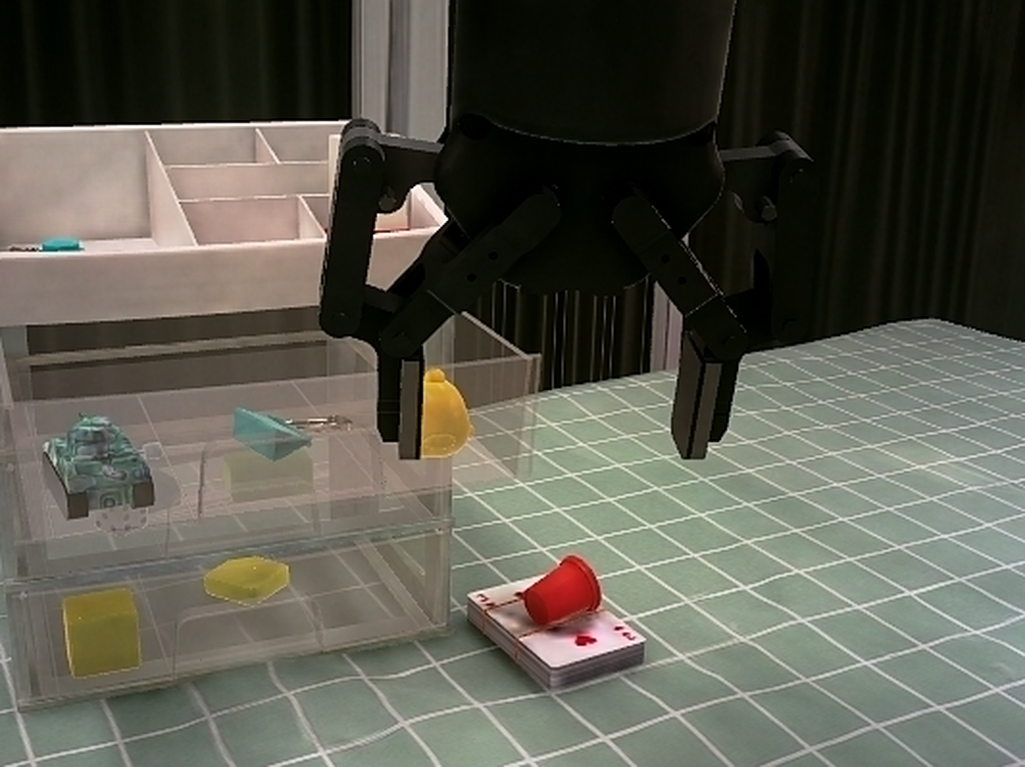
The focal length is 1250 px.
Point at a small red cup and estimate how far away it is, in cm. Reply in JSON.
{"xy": [577, 577], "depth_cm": 62.5}
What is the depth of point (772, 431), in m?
0.941
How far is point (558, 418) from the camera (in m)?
0.960
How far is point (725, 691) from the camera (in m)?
0.587
